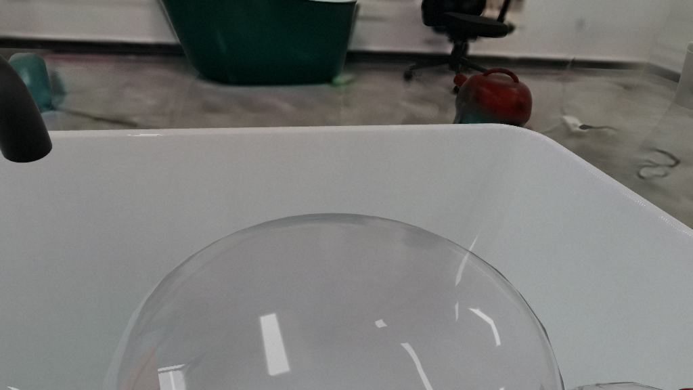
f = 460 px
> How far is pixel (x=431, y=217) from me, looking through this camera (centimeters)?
About 102.3 centimeters.
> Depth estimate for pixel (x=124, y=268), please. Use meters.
About 0.850 meters.
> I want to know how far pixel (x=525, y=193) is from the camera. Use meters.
About 0.969 meters.
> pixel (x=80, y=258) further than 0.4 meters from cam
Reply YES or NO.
YES.
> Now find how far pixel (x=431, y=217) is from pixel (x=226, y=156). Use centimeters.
About 46.8 centimeters.
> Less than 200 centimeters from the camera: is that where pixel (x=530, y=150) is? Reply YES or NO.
YES.
